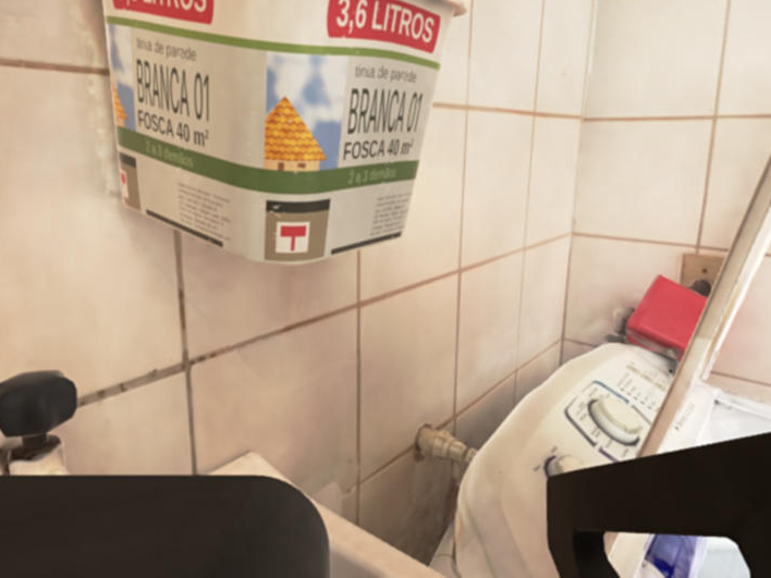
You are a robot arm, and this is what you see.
The fingertips would draw level with the black tap knob seen at (21, 412) after a forward move of 8.9 cm.
To aim the arm at point (367, 97), jog it 0.9 cm to the right and 14.8 cm up.
In the pointing direction, the distance still to close between the jaws and point (334, 549) is 32.9 cm.
The remaining forward travel before the fingers are even with point (367, 97) is 17.1 cm.
The approach depth from the fingertips to point (300, 135) is about 15.2 cm.
Measured sideways from the fingers, the position of the black tap knob seen at (21, 412) is 11.8 cm to the left.
